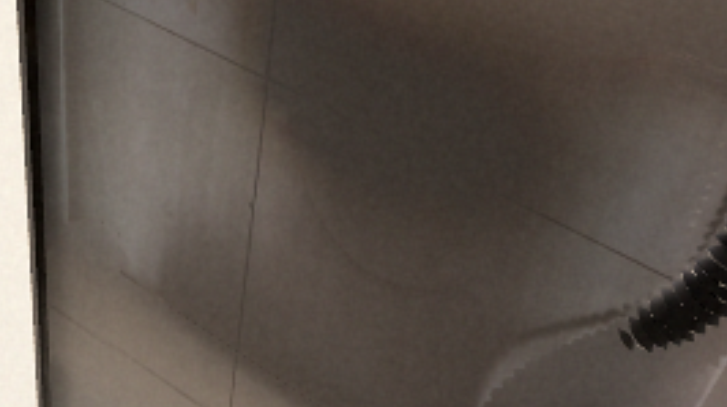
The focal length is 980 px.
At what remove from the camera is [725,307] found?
49.6cm

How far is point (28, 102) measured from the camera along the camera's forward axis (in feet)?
2.416

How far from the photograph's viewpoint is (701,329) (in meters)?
0.511

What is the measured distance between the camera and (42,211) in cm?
81.4

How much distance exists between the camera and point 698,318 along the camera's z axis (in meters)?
0.504

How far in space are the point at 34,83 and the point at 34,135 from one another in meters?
0.047

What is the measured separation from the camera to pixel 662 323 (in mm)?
520

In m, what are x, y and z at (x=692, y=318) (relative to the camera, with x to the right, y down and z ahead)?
(0.169, 0.059, 0.509)

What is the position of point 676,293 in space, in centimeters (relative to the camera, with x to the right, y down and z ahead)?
(16.0, 4.6, 50.6)

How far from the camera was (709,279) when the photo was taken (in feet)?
1.612

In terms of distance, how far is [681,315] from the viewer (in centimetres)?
50.9

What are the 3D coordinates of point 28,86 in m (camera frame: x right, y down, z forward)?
(-0.249, -0.088, 0.728)

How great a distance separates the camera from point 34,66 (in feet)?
2.371
